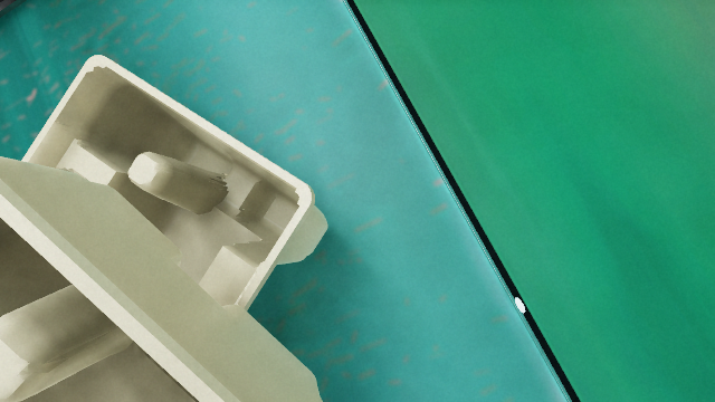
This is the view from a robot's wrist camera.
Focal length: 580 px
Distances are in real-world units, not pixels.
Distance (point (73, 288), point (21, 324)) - 1.2 in
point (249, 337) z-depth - 7.6 in
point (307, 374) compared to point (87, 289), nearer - point (87, 289)
